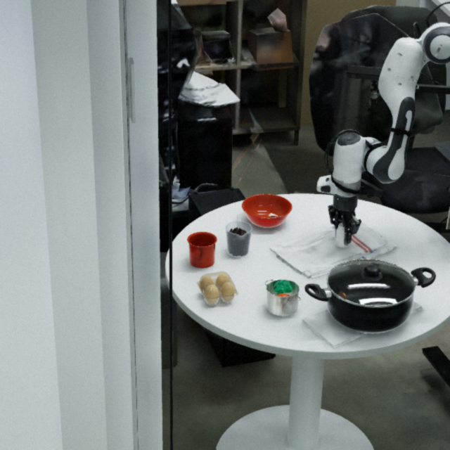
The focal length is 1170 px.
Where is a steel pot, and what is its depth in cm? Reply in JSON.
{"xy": [275, 305], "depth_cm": 328.6}
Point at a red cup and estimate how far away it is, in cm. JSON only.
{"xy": [205, 252], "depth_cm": 348.3}
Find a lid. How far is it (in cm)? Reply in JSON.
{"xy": [363, 279], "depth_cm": 322.2}
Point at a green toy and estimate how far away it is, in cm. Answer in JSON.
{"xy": [283, 287], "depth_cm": 330.2}
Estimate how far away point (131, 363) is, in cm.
197.5
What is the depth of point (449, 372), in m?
4.045
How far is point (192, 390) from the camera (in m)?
4.127
